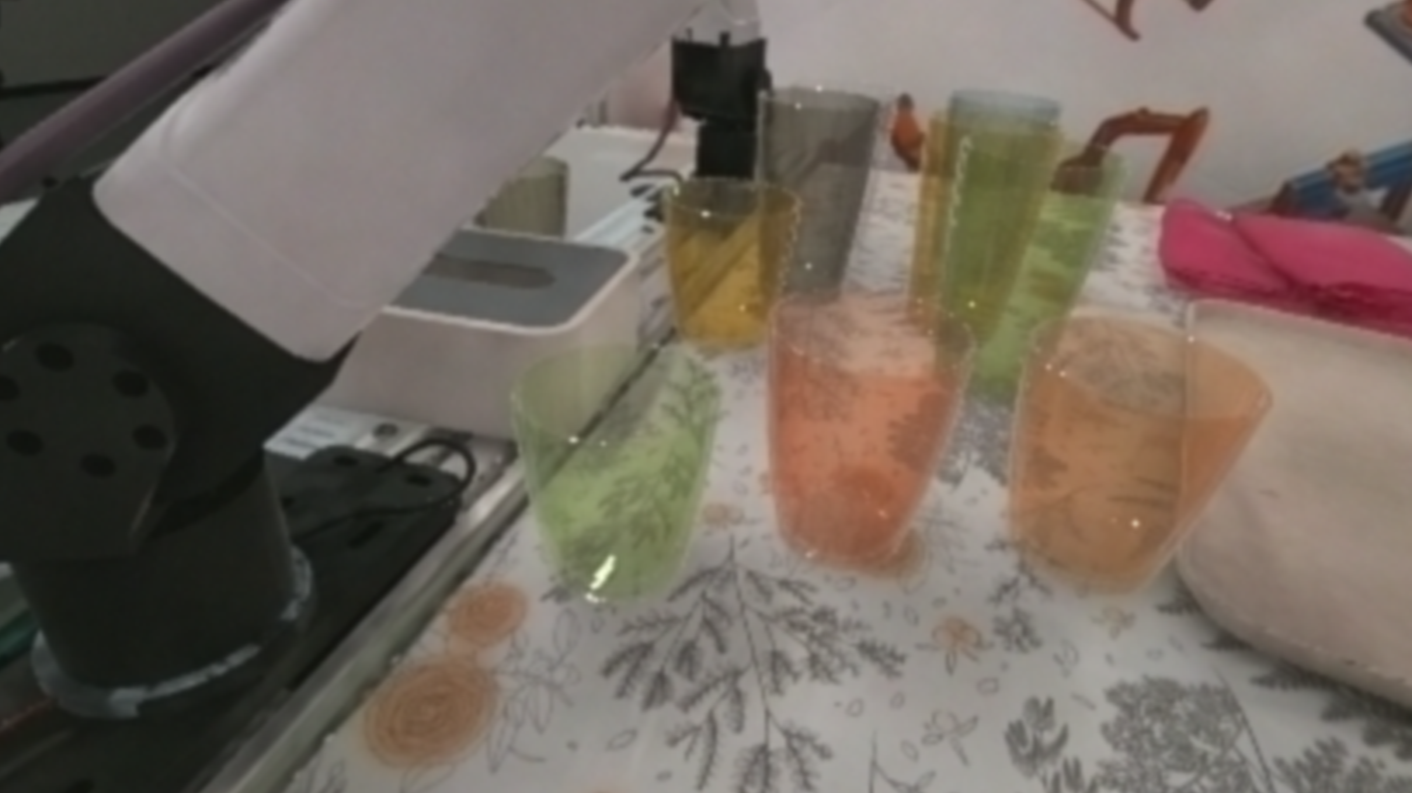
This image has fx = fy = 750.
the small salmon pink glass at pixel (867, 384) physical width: 6.9 cm
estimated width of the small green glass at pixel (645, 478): 6.3 cm
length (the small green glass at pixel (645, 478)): 10.1 cm
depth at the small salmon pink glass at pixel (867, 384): 24.9 cm
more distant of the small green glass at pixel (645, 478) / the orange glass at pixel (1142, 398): the orange glass
